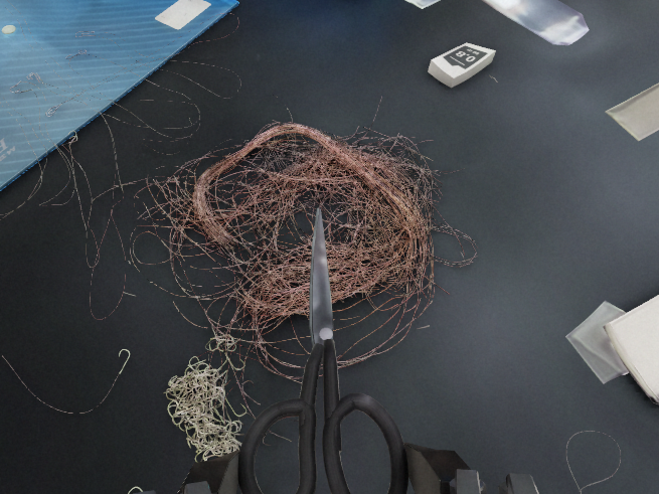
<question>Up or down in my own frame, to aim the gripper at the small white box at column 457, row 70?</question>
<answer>up</answer>
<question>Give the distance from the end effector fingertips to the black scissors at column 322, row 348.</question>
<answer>around 4.1 centimeters</answer>
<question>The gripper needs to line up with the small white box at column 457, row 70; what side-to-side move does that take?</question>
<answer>right by 13.2 centimeters</answer>
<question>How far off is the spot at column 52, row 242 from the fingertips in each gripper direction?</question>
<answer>left by 18.7 centimeters, up by 9.4 centimeters, forward by 16.3 centimeters</answer>
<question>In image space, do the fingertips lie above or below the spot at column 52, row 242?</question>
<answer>below</answer>
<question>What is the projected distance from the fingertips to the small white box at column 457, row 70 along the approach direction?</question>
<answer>around 22.1 centimeters</answer>
